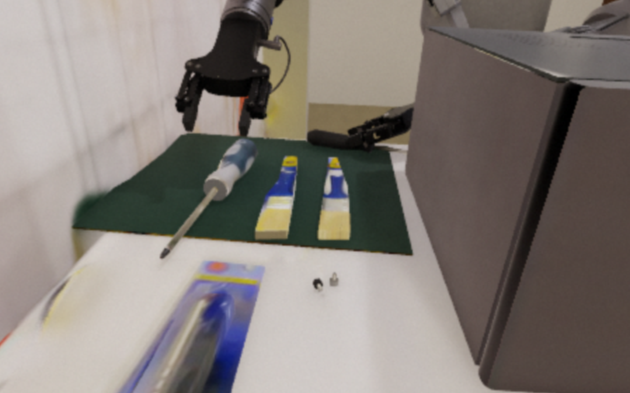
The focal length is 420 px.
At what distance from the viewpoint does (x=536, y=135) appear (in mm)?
199

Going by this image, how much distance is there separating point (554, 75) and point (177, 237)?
29.6cm

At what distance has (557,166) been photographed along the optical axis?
7.20 inches

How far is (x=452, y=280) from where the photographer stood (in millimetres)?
315

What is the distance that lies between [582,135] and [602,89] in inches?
0.76

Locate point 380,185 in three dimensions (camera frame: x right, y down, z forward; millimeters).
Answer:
(78, -12, 497)

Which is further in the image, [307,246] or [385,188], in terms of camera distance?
[385,188]

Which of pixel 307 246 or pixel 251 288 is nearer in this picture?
pixel 251 288

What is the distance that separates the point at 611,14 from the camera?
608mm

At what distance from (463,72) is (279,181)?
0.23 meters

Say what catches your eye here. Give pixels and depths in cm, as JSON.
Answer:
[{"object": "blue grey screwdriver", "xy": [246, 150], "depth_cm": 50.1}, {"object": "blue paint brush", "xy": [270, 222], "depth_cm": 39.1}, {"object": "packaged soldering iron", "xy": [194, 337], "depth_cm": 24.6}]

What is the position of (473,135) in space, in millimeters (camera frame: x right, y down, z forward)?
(109, -42, 288)

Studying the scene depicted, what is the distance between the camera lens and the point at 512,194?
0.724 feet

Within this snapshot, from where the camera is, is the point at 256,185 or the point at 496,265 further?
the point at 256,185

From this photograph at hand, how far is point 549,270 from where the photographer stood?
0.20 m

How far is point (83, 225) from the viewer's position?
392 millimetres

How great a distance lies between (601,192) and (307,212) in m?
0.28

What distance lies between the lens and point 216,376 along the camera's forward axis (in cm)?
24.2
